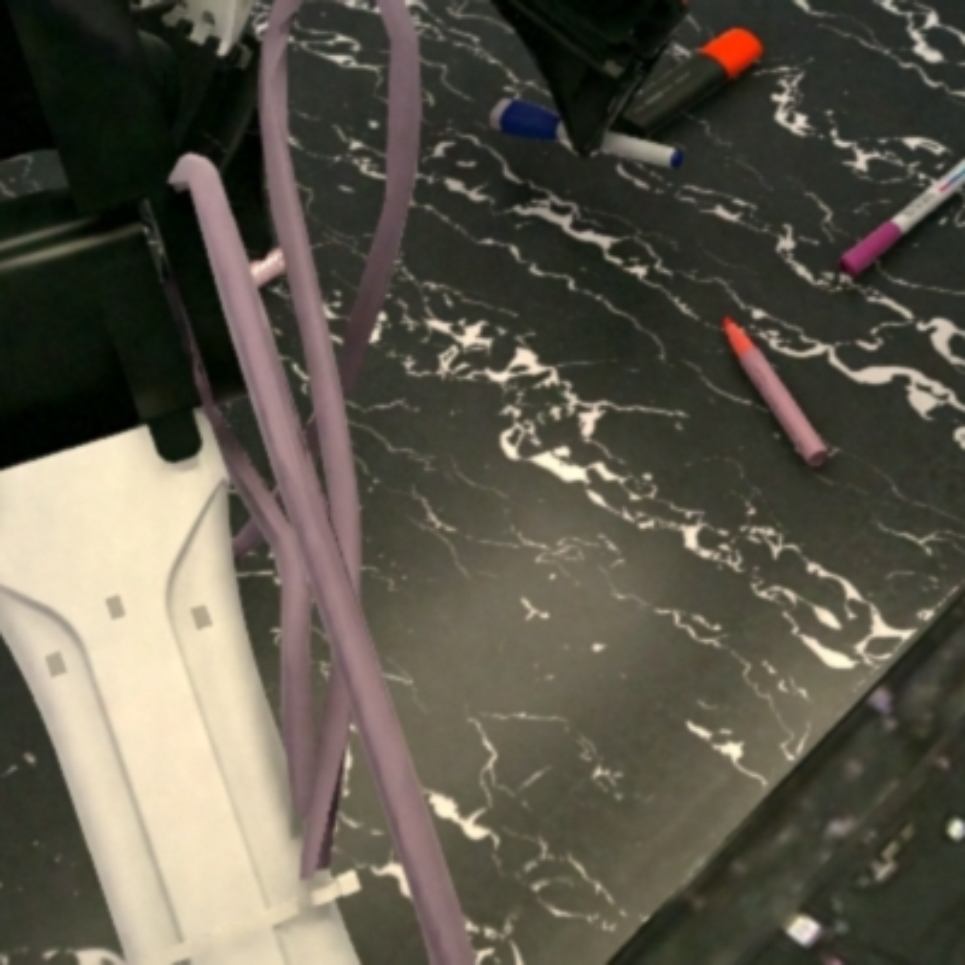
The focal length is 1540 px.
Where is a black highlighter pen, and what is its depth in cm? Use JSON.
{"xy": [700, 83], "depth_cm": 89.5}
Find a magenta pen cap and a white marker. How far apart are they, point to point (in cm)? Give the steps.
Magenta pen cap: pixel (869, 252), depth ≈ 80.1 cm
White marker: pixel (642, 150), depth ≈ 82.0 cm
Difference across the image ≈ 13.0 cm
Depth difference = 82.0 − 80.1 = 1.9 cm
Total distance = √(difference across the image² + depth difference²) = √(13.0² + 1.9²) = 13.1 cm
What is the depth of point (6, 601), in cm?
35.0
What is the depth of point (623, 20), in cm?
74.7
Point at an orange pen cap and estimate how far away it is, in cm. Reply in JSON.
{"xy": [727, 51], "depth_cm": 90.9}
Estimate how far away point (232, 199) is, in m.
0.734
